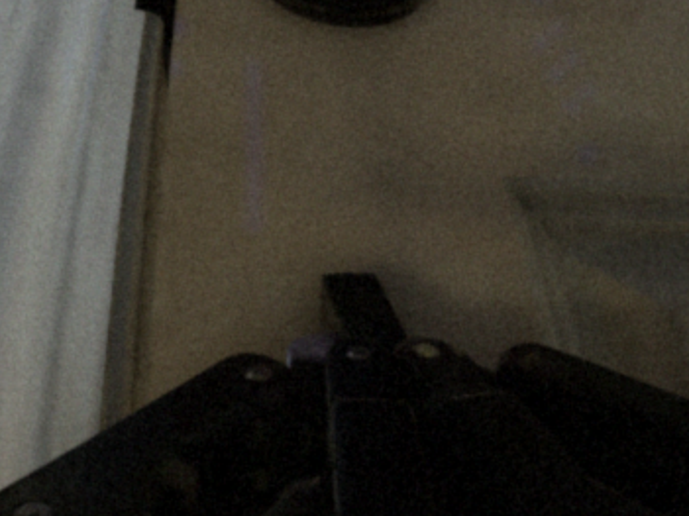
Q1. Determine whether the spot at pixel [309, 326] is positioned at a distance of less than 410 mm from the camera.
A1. yes

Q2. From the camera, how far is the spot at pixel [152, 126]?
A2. 214 mm

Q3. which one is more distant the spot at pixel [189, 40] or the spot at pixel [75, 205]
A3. the spot at pixel [189, 40]

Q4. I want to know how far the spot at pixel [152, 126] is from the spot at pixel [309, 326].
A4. 85 mm

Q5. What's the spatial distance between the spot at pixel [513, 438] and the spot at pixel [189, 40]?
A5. 183 mm

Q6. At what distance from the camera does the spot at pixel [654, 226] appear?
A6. 222 mm

